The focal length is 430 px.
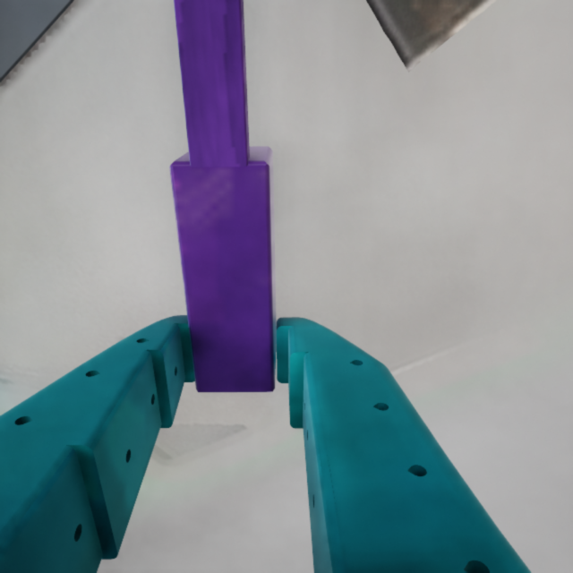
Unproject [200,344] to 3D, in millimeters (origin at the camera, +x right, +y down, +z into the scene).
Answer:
(-14, 10, 71)

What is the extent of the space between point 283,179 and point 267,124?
0.046ft

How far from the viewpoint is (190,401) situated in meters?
0.140

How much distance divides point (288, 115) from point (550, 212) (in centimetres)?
7.3

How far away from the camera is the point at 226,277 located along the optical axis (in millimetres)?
66

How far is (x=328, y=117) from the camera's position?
10.3 cm

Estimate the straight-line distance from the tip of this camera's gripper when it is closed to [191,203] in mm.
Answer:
32

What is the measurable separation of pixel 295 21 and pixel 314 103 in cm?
1.7

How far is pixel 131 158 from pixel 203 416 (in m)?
0.084

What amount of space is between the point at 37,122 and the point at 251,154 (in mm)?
70

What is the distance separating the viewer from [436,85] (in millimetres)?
100

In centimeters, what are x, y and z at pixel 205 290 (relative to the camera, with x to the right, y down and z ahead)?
(-1.3, 0.1, 6.6)

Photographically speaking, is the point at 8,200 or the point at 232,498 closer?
the point at 8,200

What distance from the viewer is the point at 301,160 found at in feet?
0.351

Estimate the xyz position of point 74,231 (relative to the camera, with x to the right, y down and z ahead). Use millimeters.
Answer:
(-57, -15, 115)

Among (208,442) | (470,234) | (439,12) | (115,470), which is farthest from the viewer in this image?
(208,442)

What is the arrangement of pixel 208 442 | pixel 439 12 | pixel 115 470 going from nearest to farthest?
pixel 115 470 < pixel 439 12 < pixel 208 442

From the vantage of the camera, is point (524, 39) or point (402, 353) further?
point (402, 353)

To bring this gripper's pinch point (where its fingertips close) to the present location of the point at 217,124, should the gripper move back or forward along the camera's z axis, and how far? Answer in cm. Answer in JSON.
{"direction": "back", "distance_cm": 2.6}

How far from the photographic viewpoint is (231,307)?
2.66 inches

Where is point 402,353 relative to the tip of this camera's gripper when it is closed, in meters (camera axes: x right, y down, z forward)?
(0.036, 0.013, 0.050)

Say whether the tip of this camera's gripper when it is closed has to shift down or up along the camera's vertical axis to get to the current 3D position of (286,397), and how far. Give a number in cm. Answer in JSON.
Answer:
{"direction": "down", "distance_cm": 2.9}

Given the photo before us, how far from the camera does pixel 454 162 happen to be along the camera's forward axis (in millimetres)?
107

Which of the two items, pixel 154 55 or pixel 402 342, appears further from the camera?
pixel 402 342

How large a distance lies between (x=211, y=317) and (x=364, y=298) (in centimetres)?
6.5

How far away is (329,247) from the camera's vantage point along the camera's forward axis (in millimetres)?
117

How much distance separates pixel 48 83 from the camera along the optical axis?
0.099 m
